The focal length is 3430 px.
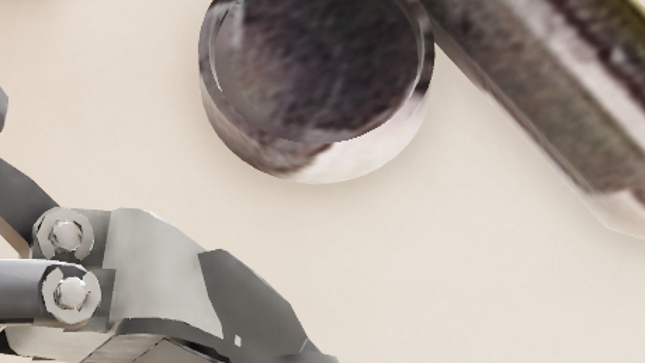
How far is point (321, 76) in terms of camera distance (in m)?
0.635

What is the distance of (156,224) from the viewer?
515 millimetres

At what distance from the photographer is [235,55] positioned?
0.636m

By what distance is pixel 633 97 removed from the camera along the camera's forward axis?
24.80 inches

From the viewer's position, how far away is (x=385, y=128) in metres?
0.626

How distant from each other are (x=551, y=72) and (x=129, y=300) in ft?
0.470

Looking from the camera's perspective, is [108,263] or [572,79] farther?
[572,79]

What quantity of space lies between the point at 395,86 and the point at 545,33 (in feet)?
0.097

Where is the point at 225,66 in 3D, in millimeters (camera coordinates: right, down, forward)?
(-18, -21, 635)

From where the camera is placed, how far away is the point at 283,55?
2.088 feet

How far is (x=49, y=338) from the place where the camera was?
53.0 cm

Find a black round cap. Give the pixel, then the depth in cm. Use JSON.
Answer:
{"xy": [284, 56], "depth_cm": 63.6}

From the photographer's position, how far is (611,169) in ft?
2.048

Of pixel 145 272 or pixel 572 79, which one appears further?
pixel 572 79

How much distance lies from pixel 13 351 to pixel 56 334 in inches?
1.18

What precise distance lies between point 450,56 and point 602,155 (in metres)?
0.038

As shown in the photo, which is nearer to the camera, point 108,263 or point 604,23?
point 108,263

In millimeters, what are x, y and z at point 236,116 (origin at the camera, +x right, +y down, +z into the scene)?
(-16, -12, 627)
